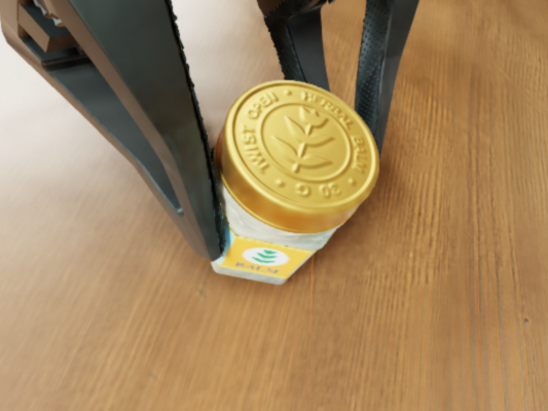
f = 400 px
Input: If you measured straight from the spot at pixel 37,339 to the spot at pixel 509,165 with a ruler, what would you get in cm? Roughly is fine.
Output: 20
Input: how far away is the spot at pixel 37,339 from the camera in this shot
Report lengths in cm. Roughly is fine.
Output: 10
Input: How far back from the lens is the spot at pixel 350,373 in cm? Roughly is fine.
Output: 12
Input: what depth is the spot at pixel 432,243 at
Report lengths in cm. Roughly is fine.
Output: 16
